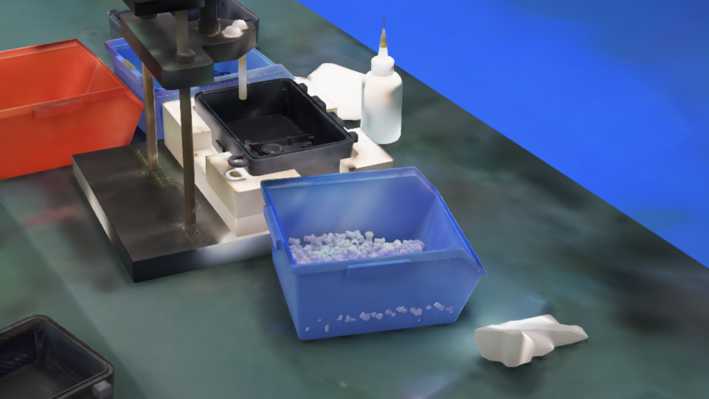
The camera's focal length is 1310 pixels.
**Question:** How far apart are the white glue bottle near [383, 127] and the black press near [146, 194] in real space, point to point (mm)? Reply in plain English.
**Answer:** Going straight from the white glue bottle near [383, 127] to the black press near [146, 194] covers 236 mm.

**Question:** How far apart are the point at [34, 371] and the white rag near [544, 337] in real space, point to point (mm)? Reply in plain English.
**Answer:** Going straight from the point at [34, 371] to the white rag near [544, 337] covers 348 mm.

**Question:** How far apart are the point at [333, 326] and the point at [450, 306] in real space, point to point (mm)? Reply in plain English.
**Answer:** Going straight from the point at [333, 326] to the point at [450, 306] covers 85 mm.

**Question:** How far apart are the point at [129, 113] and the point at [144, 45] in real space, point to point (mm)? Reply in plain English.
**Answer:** Going straight from the point at [129, 113] to the point at [144, 45] covers 178 mm.

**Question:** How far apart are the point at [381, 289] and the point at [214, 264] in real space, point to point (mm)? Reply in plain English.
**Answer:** Going straight from the point at [381, 289] to the point at [214, 264] covers 156 mm.

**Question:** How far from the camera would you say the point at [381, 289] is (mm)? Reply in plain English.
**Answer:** From where the picture was taken, the point at [381, 289] is about 909 mm away.

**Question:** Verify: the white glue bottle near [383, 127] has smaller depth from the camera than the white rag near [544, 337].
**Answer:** no

